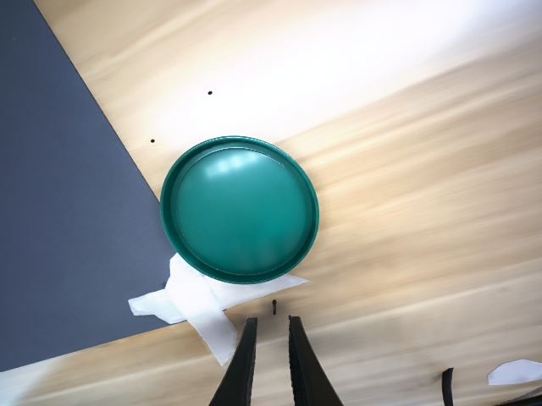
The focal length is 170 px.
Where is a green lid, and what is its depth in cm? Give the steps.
Position in the image: (240, 227)
Opposite edges: (160, 210), (319, 210)
Size in the image = 319 − 160 = 159 px
Physical size ≈ 8.8 cm
Distance = focal length × physical size / size in the image = 170 × 8.8 / 159 = 9.4 cm
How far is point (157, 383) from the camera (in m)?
0.156
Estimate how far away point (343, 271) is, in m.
0.113
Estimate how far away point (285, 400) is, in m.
0.161
